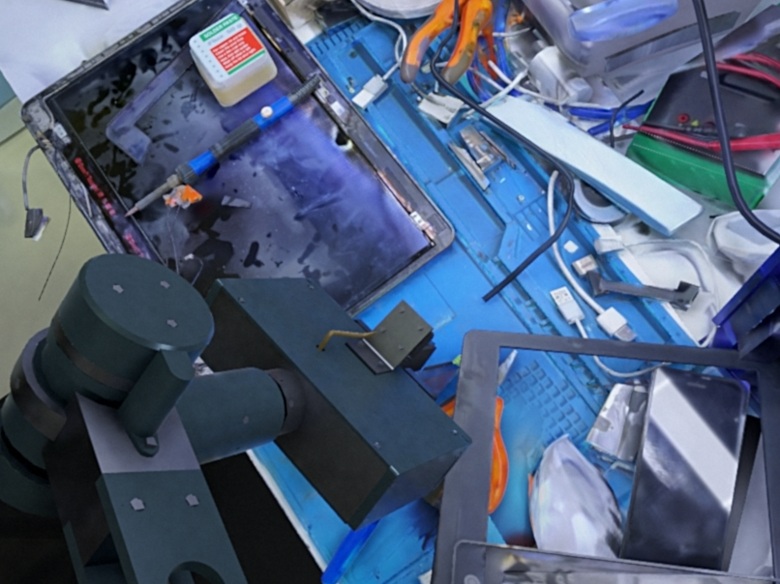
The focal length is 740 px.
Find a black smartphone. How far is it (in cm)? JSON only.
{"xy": [676, 531], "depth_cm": 49.4}
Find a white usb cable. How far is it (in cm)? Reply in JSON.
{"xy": [612, 320], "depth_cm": 55.6}
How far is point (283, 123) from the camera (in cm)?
62.6
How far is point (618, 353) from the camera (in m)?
0.51
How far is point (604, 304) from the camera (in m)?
0.57
